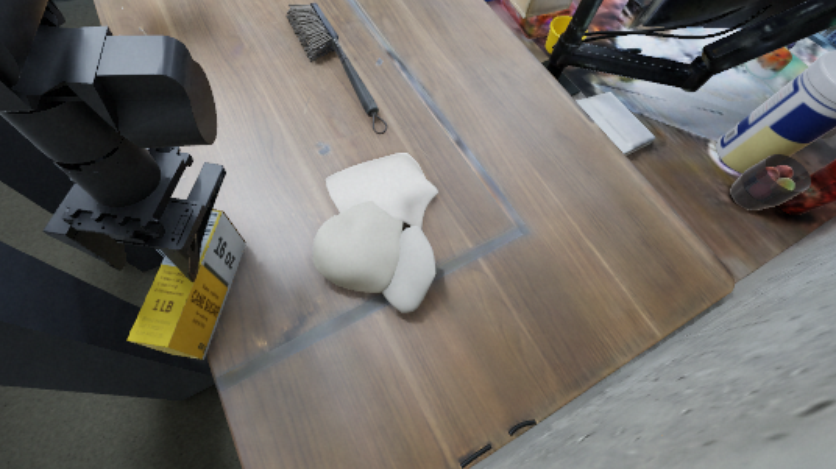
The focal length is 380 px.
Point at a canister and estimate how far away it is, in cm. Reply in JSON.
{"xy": [793, 106], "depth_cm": 65.1}
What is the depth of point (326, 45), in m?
0.701
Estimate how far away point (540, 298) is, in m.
0.547
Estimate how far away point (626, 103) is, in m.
0.836
